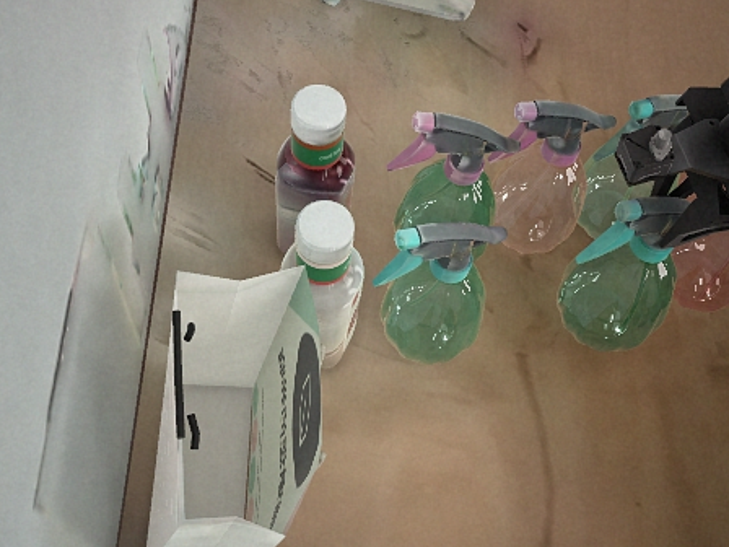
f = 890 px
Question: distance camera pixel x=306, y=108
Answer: 0.633 m

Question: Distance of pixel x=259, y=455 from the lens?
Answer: 0.694 m

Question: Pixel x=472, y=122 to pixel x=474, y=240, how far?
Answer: 0.097 m

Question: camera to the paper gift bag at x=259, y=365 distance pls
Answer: 0.714 m

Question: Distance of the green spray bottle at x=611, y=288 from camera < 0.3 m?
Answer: no

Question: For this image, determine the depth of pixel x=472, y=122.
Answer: 0.674 m

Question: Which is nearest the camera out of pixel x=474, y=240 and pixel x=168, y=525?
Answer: pixel x=168, y=525

